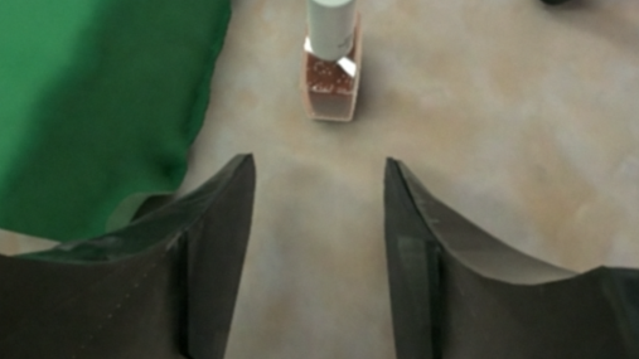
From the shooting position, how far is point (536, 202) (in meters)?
0.173

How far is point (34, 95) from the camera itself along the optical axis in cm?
12.1

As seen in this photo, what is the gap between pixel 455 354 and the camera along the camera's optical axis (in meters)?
0.080

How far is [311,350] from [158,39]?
0.123 m

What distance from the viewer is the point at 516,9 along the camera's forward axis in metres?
0.191

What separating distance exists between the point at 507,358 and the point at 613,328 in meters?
0.023

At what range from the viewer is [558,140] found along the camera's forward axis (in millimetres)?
178

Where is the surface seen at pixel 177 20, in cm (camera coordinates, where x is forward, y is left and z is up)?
(16.4, 5.2, 5.9)

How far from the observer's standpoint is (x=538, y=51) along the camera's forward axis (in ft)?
0.612

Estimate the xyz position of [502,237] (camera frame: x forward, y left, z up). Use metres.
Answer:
(0.171, -0.070, -0.021)

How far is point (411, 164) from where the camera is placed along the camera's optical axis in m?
0.179

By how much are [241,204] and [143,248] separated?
2.27 inches

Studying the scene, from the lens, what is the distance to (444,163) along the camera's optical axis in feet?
0.584

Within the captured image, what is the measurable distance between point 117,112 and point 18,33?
0.111 ft

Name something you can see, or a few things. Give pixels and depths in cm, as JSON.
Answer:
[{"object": "white nail polish cap", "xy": [325, 15], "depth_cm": 12.8}, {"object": "small bottle", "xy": [329, 90], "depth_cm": 15.4}]
